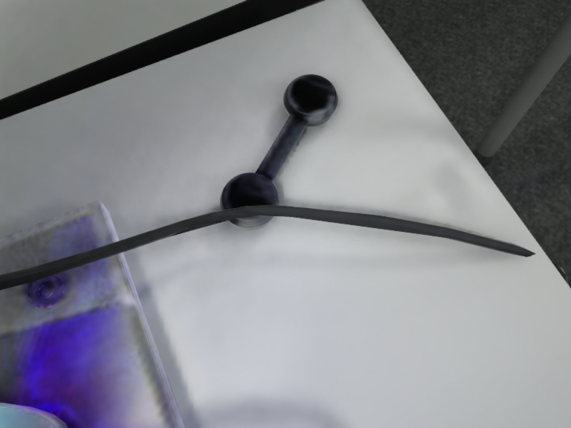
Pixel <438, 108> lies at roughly 25.7 cm from the camera.
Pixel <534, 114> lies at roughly 116.3 cm from the camera.
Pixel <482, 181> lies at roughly 24.0 cm from the camera.
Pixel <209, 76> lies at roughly 26.5 cm from the camera.
